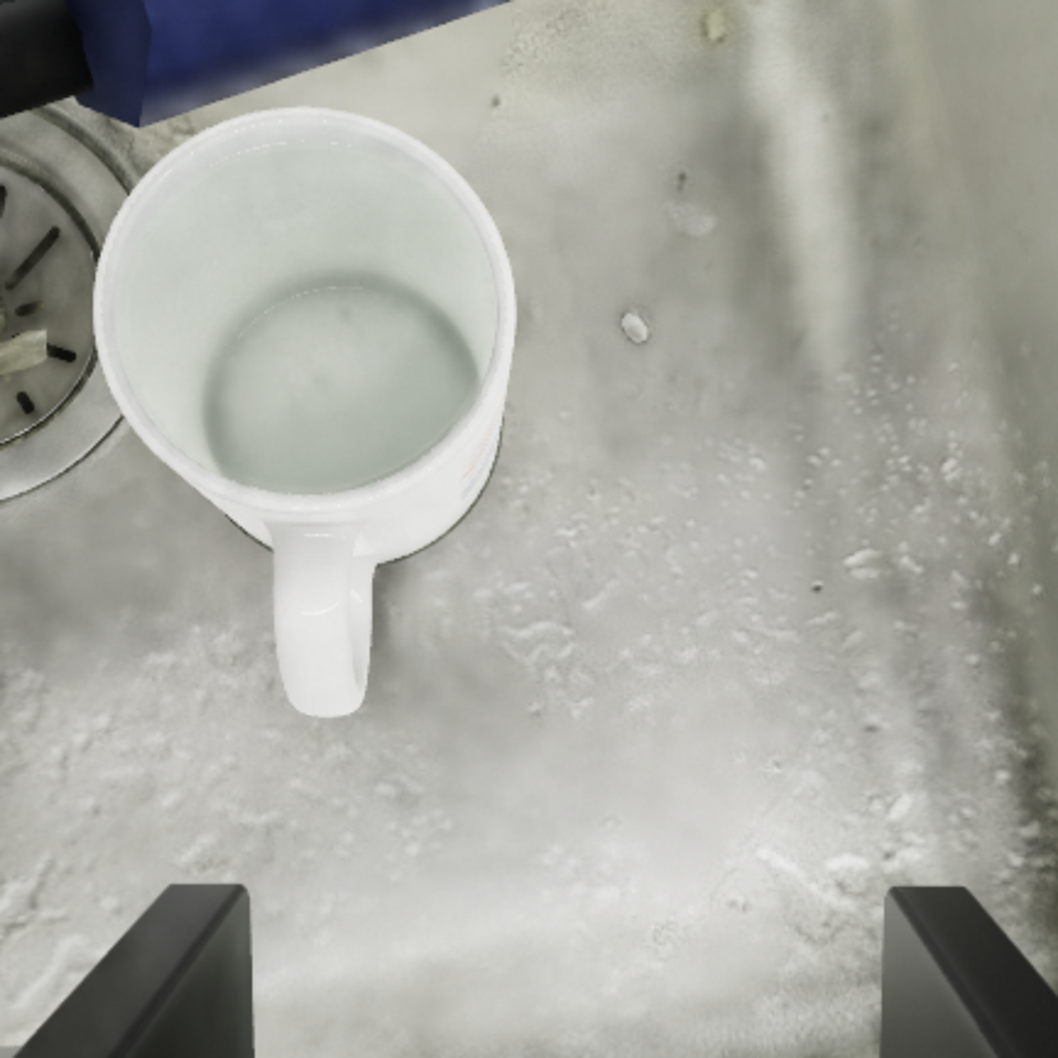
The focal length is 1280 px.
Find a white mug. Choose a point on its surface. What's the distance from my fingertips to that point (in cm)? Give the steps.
Where the fingertips would meet: pixel (568, 979), depth ~ 11.9 cm
White mug: pixel (302, 402), depth ~ 24.9 cm
Ahead = object depth - fingertip depth = 24.9 - 11.9 = 13.0 cm
Right of the fingertips ~ -5.2 cm
Down from the fingertips ~ -7.2 cm
Straight-line distance = sqrt(ahead**2 + right**2 + down**2) = sqrt(13.0**2 + (-5.2)**2 + (-7.2)**2) = 15.7 cm
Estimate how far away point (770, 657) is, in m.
0.346
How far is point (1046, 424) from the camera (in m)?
0.308
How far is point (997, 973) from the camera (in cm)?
9.3
